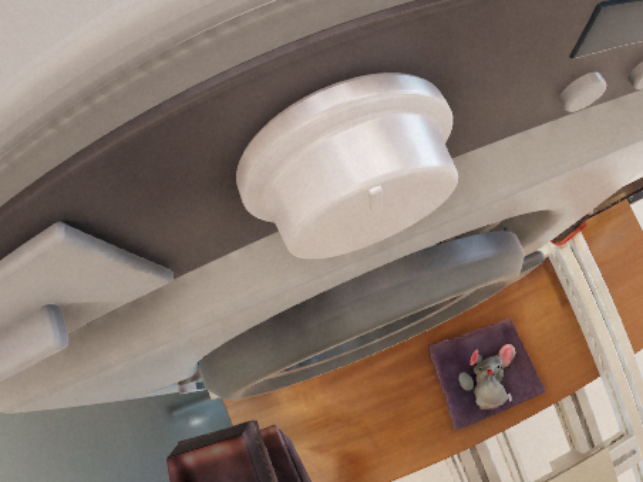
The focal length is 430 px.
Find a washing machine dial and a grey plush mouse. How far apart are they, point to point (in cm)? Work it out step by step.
Washing machine dial: at (370, 162), depth ≈ 7.1 cm
Grey plush mouse: at (492, 371), depth ≈ 42.9 cm
Offset in the image plane ≈ 19.6 cm
Depth offset = 42.9 - 7.1 = 35.8 cm
Total distance = √(offset in the image plane² + depth offset²) = √(19.6² + 35.8²) = 40.8 cm
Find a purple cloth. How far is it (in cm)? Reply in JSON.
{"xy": [524, 376], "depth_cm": 46.6}
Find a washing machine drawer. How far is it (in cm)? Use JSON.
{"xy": [24, 312], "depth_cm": 8.8}
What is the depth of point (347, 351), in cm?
36.0
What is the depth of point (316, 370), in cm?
35.8
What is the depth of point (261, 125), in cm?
7.4
